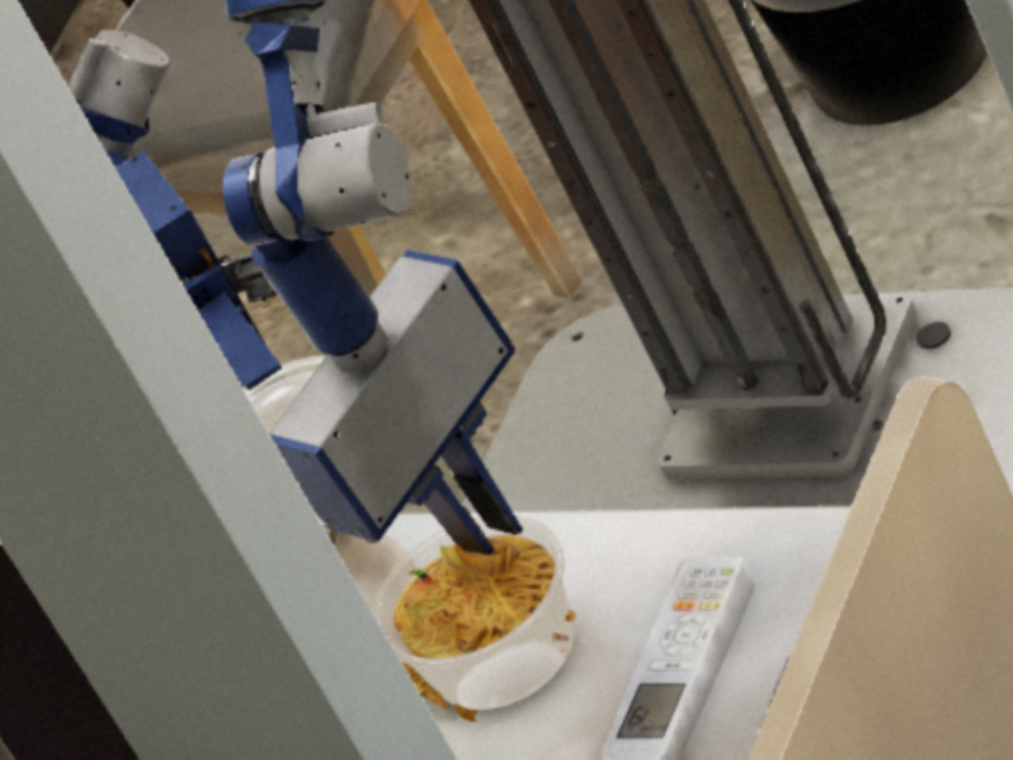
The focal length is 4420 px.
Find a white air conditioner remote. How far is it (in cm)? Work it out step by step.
Position in the image: (692, 600)
Endpoints: (645, 646), (716, 677)
Size in the image = √((716 − 645)² + (677 − 646)²) = 77 px
Physical size ≈ 4.9 cm
Depth = focal length × physical size ÷ size in the image = 4420 × 4.9 ÷ 77 = 281.3 cm
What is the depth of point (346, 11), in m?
4.057
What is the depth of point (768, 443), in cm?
346.8
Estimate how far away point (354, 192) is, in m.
2.476
